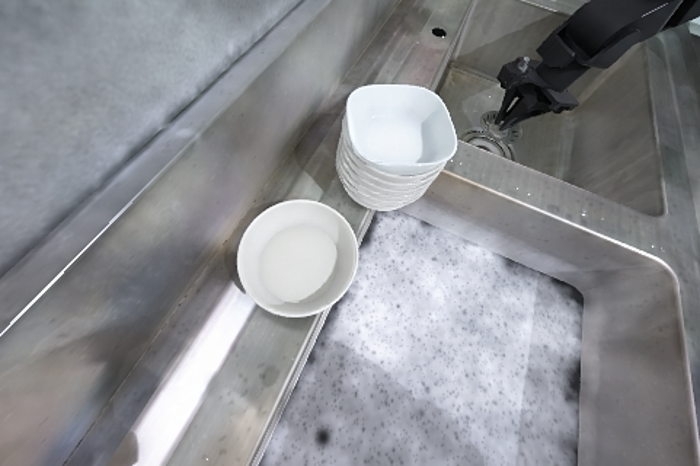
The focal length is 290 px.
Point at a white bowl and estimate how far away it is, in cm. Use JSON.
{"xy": [419, 123], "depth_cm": 26.6}
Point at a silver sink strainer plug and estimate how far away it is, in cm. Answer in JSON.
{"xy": [508, 137], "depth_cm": 52.7}
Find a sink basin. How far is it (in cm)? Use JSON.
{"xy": [623, 455], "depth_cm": 26.8}
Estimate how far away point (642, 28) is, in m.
0.363
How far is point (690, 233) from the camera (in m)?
0.322
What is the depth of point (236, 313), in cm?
23.5
